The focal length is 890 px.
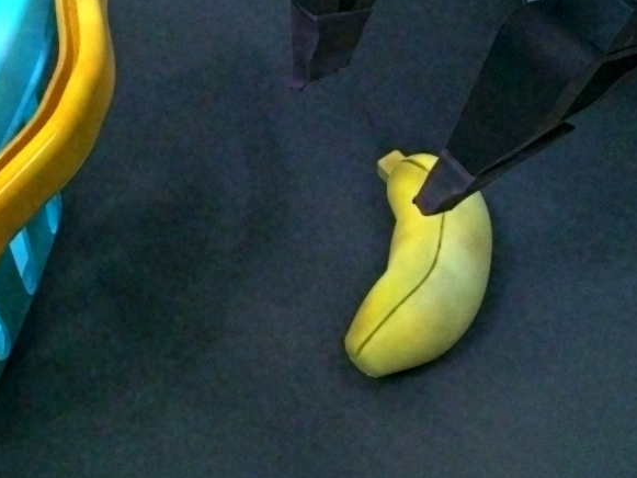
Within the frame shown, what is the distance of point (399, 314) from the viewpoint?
29.6 cm

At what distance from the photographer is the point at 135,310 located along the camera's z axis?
1.104 ft

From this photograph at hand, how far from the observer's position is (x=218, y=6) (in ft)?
1.415

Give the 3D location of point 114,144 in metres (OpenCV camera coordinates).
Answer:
(-0.089, -0.041, 0.384)

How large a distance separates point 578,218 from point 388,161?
0.080 meters

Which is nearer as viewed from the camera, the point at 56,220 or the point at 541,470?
the point at 541,470

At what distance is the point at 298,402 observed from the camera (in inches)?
12.35

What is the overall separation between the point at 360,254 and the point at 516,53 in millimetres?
165

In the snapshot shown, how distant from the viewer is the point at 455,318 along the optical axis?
0.984 ft

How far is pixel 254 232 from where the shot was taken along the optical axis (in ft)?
1.166

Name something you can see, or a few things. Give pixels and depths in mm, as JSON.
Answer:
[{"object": "yellow banana", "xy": [428, 259], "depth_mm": 304}]

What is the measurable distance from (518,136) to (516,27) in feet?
0.088

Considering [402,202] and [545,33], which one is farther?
[402,202]

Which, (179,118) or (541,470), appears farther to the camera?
(179,118)

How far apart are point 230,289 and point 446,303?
8.8cm

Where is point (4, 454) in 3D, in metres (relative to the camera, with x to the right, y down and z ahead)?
(-0.110, 0.075, 0.305)

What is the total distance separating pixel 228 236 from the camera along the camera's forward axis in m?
0.355

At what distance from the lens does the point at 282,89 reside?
1.310 feet
